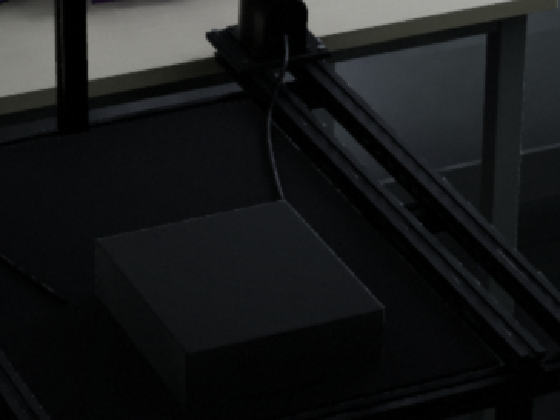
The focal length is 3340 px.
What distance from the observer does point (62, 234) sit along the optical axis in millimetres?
3816

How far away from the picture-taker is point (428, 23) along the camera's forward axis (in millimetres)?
4320

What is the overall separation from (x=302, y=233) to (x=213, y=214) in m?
0.204

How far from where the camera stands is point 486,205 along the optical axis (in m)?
4.559

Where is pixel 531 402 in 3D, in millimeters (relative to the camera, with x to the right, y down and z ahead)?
(271, 207, 3591)

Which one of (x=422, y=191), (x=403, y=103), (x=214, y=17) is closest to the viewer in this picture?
(x=422, y=191)

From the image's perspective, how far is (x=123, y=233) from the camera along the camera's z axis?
3.820 meters

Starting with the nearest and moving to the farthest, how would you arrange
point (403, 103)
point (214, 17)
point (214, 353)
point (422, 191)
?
1. point (214, 353)
2. point (422, 191)
3. point (214, 17)
4. point (403, 103)

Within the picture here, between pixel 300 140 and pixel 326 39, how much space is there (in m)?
0.293

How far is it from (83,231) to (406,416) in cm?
50.0

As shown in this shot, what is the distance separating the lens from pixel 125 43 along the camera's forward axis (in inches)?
166.80

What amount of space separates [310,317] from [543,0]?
0.989m

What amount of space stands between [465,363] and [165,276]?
13.24 inches

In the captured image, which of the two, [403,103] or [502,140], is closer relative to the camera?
[502,140]

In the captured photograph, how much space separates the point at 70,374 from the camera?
355.5 cm

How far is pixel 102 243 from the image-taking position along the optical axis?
3.659 metres

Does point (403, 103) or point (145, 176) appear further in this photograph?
point (403, 103)

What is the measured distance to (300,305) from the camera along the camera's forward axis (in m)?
3.549

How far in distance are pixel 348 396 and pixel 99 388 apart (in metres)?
0.263

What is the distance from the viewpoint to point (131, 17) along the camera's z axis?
14.116 feet

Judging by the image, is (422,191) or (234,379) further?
(422,191)

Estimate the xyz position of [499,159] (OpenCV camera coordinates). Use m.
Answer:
(0.297, -0.069, 4.509)

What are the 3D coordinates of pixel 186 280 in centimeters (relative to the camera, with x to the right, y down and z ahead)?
(-10.0, 7.6, 359.1)
